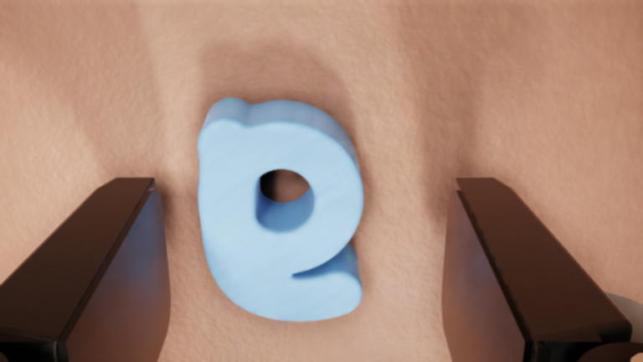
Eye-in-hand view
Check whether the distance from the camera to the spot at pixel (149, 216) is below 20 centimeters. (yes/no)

Yes.

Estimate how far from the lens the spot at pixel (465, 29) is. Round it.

Around 10 centimeters.

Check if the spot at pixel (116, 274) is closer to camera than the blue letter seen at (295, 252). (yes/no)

Yes.

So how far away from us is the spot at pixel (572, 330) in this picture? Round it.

Around 6 centimeters.

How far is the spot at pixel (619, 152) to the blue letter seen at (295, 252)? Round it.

Around 5 centimeters.

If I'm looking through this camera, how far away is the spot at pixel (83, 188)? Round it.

Around 11 centimeters.

